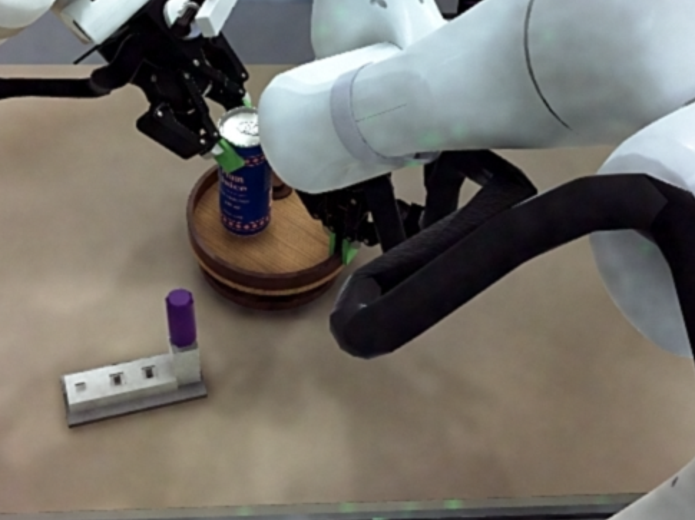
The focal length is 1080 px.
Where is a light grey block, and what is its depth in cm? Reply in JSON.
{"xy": [161, 383], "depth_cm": 100.9}
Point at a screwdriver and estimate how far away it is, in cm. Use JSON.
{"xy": [176, 317], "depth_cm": 94.9}
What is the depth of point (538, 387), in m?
1.053
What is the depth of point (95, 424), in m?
1.001
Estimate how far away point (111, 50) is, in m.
0.950
